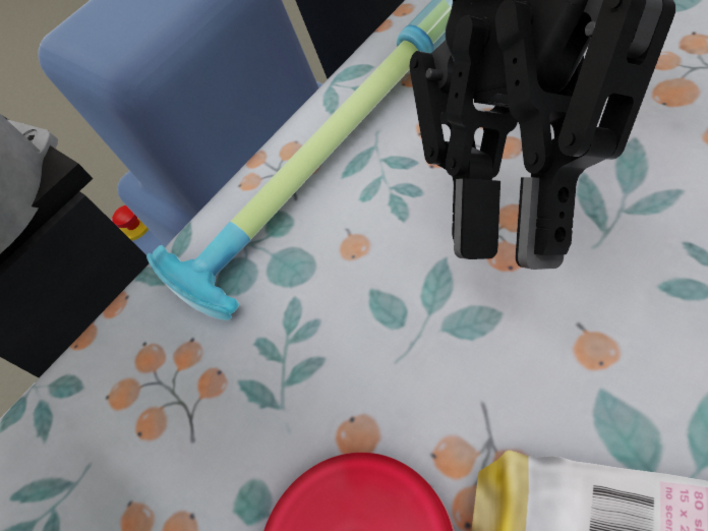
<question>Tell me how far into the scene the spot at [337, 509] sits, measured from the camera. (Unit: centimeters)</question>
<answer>about 29.8 centimetres</answer>
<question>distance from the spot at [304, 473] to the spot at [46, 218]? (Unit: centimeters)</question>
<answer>about 32.7 centimetres</answer>
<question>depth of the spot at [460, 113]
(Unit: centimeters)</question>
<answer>about 27.1 centimetres</answer>
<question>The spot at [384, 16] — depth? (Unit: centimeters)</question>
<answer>about 68.8 centimetres</answer>
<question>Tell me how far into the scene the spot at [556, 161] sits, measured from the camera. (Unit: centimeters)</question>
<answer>about 23.5 centimetres</answer>
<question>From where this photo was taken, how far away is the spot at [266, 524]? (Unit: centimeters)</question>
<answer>about 30.5 centimetres</answer>
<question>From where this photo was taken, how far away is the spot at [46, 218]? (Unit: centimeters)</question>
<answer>about 50.7 centimetres</answer>
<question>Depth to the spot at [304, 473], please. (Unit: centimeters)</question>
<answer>about 31.3 centimetres</answer>
